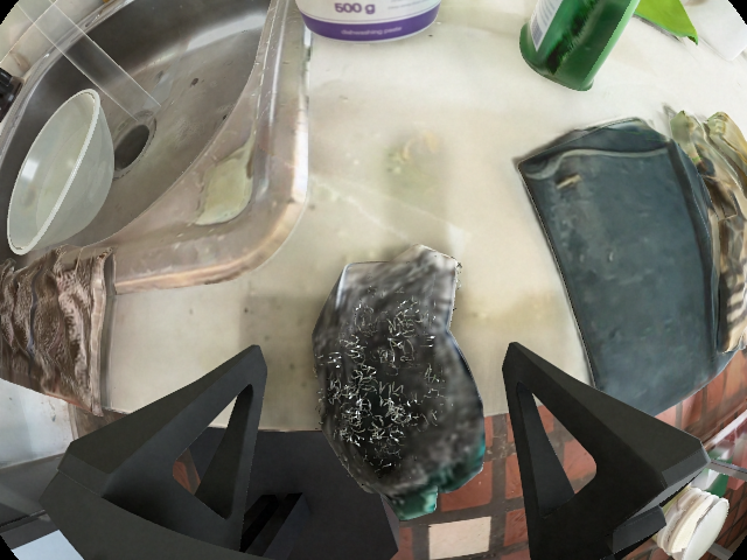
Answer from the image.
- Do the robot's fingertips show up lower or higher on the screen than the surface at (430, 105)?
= lower
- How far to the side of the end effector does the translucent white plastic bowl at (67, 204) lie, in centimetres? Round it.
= left 34
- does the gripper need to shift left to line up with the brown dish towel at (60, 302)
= yes
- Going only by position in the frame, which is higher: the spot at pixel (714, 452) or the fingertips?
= the fingertips
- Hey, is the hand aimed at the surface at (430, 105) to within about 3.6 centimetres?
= no
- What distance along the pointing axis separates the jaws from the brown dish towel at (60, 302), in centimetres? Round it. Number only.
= 2
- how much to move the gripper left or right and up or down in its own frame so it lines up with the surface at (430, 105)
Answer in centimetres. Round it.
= right 2, up 9
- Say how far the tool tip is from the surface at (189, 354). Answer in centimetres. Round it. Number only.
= 9
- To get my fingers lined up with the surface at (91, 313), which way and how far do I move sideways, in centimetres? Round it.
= left 16
